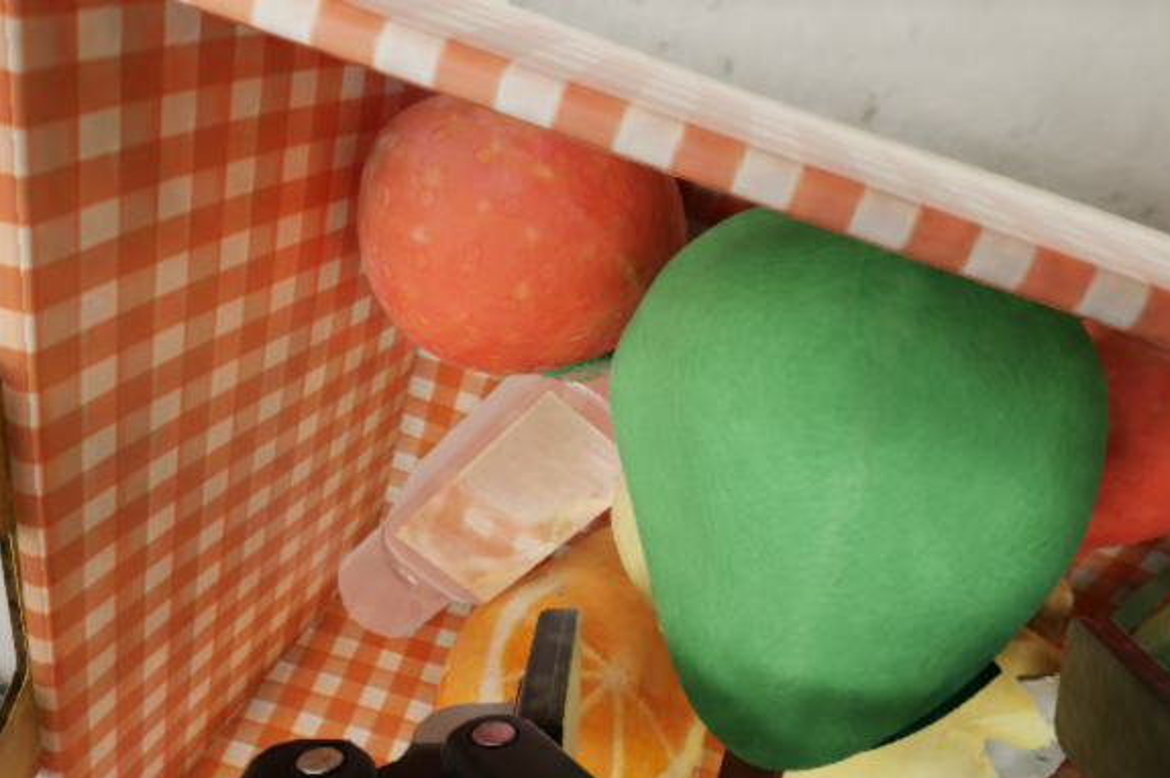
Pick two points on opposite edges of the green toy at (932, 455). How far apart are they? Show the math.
Actual size ≈ 6.5 cm
Edges: (642, 548), (1108, 399)
Size in pixels = √((1108 - 642)² + (548 - 399)²) = 489 px
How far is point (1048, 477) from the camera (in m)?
0.112
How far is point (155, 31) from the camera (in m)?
0.107
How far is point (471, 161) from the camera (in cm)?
14.1
